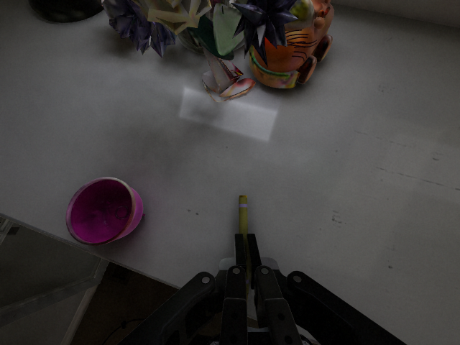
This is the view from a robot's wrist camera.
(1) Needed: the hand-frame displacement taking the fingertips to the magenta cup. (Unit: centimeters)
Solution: Left: 14.8 cm, up: 2.1 cm, forward: 2.4 cm.
